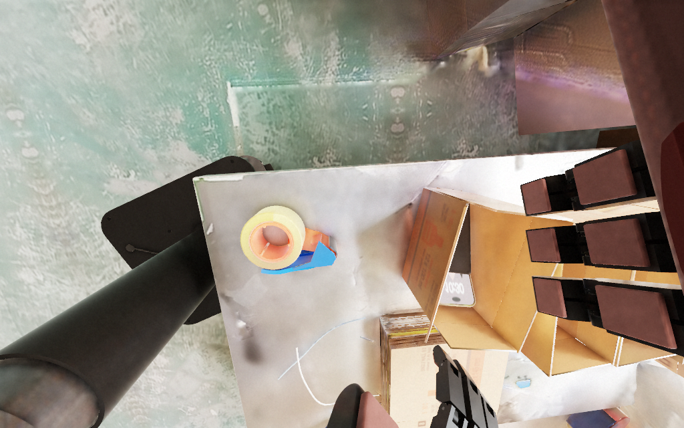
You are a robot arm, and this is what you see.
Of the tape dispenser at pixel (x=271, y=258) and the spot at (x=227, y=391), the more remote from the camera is the spot at (x=227, y=391).
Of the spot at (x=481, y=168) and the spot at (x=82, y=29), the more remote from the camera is the spot at (x=82, y=29).
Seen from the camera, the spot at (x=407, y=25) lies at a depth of 105.2 cm.
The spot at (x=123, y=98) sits 104.9 cm from the camera.
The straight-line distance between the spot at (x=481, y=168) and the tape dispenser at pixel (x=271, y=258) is 45.9 cm.
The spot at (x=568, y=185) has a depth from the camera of 15.3 cm.
